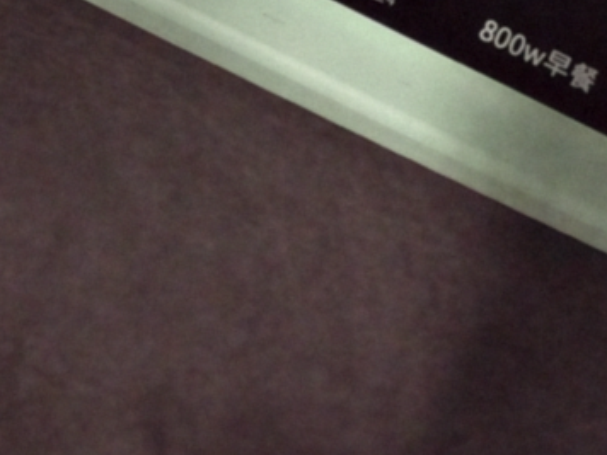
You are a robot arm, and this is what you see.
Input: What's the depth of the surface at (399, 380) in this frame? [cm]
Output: 25.1 cm
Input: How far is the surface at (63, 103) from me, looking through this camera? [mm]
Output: 259 mm
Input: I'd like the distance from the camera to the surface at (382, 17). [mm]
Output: 201 mm
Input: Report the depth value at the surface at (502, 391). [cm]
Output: 25.0 cm
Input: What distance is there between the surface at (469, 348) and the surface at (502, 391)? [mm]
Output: 13 mm
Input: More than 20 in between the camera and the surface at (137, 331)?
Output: no
